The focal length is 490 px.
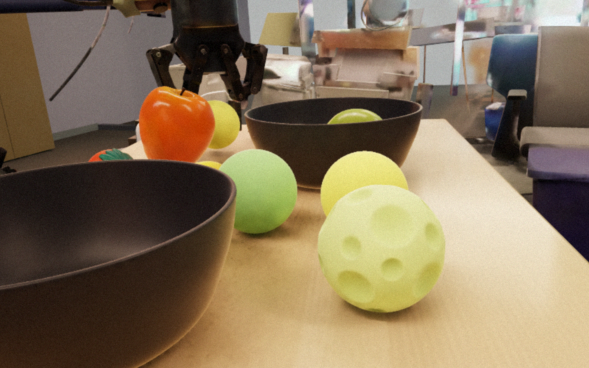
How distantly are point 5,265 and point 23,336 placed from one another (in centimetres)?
14.2

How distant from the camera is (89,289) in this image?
0.166 m

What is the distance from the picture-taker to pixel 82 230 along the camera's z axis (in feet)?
1.021

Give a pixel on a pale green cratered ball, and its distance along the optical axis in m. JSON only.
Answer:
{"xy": [405, 250], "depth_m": 0.220}

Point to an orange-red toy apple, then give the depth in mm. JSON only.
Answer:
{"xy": [170, 131], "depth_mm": 485}

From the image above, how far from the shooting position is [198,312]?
0.222m

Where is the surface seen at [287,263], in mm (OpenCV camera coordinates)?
(-4, 50, 307)

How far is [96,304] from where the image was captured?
0.558 ft

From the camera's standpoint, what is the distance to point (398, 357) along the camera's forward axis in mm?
212

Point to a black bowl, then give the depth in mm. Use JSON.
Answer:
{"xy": [45, 307], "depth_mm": 162}

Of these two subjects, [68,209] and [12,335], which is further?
[68,209]

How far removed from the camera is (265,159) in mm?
337

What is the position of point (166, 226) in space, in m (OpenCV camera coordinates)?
(-0.079, 0.026, 0.307)

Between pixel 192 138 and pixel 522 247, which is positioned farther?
pixel 192 138

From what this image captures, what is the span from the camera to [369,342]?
0.224m

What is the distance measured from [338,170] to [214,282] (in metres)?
0.126

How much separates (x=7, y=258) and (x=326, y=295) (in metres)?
0.184

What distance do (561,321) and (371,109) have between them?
347 millimetres

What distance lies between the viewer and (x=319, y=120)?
0.558 m
